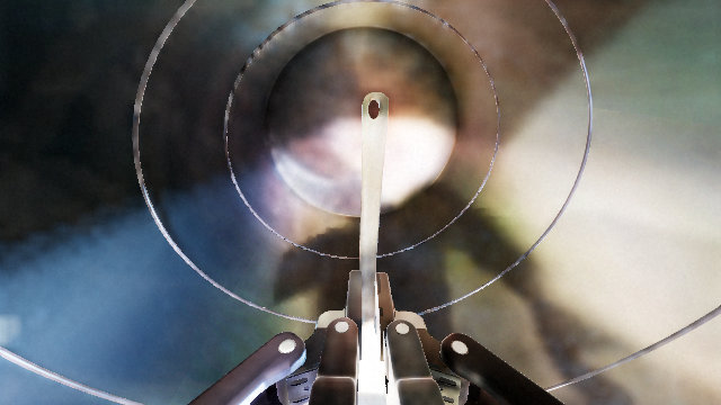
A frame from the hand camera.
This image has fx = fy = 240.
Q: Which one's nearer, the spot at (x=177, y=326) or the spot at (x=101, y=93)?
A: the spot at (x=101, y=93)
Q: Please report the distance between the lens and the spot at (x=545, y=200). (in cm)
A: about 13.3 cm
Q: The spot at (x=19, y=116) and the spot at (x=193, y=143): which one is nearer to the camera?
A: the spot at (x=19, y=116)
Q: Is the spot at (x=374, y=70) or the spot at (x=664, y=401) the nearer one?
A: the spot at (x=664, y=401)
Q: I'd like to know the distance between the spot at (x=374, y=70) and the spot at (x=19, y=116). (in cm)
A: about 16.6 cm
